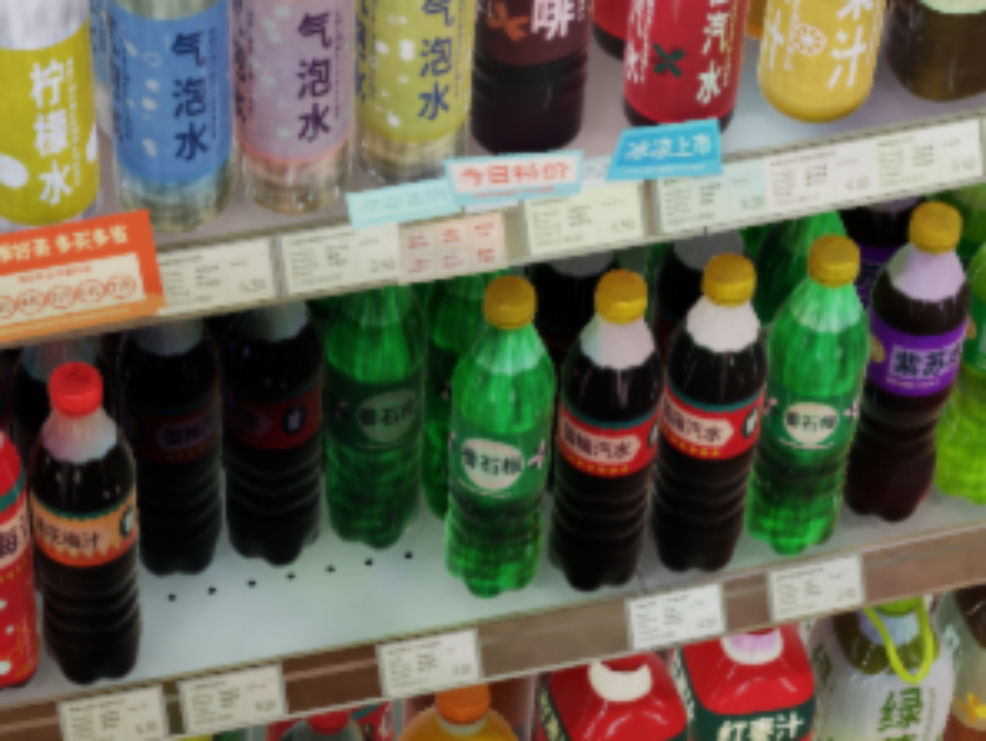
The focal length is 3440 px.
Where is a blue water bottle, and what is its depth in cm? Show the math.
Pixel: (164, 131)
Edges: (109, 66), (231, 62)
Size in the image = √((231 - 109)² + (66 - 62)²) = 122 px
Real size ≈ 6.1 cm
Distance from the camera = focal length · real size / size in the image = 3440 · 6.1 / 122 = 172.0 cm
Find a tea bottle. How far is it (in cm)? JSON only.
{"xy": [944, 61], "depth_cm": 184.9}
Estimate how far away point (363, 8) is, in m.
1.734
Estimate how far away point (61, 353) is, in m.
1.940
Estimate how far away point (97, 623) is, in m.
2.011
